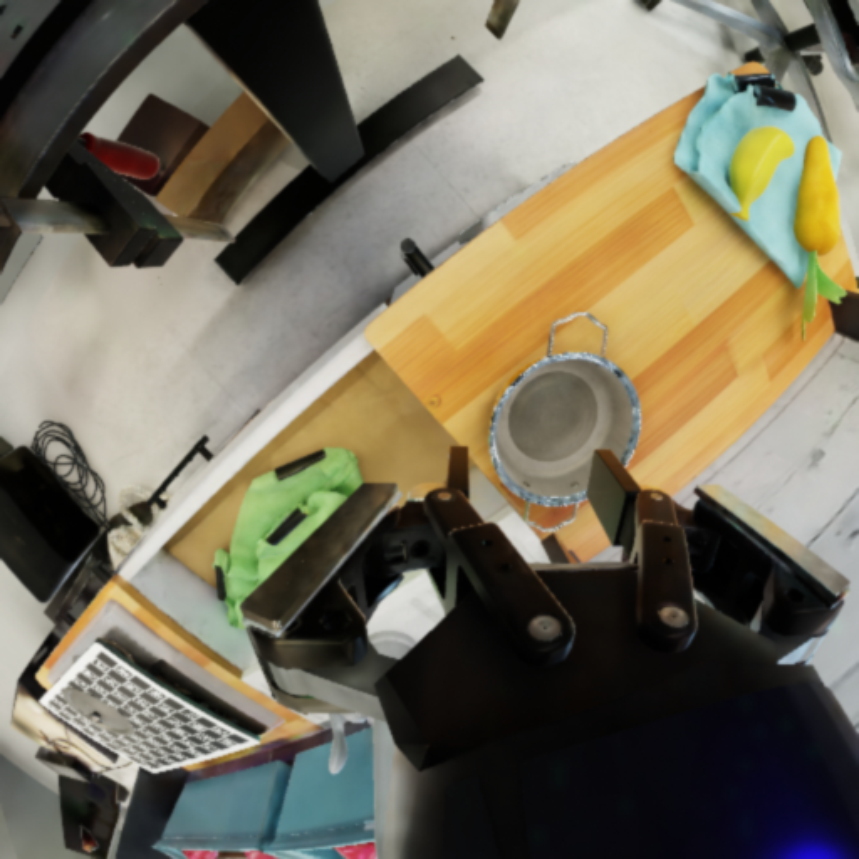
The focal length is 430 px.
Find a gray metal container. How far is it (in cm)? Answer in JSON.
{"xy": [534, 426], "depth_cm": 27.3}
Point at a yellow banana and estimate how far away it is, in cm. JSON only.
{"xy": [759, 155], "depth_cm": 17.8}
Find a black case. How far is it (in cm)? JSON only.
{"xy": [37, 510], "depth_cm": 73.7}
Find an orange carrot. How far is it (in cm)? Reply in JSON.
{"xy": [814, 180], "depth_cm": 18.7}
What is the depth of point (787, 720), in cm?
2.5
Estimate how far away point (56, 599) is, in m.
1.011
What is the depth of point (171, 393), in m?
0.812
